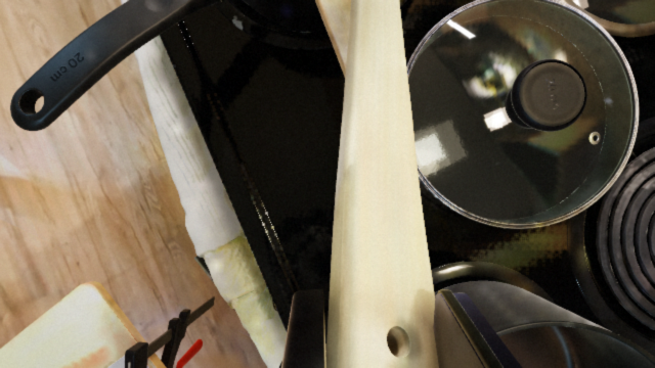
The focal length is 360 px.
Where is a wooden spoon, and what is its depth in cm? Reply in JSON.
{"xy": [403, 305], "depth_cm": 7.7}
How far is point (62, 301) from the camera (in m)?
0.53
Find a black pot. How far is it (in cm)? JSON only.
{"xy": [123, 41], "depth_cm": 24.7}
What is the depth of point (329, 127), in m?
0.35
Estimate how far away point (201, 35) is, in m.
0.35
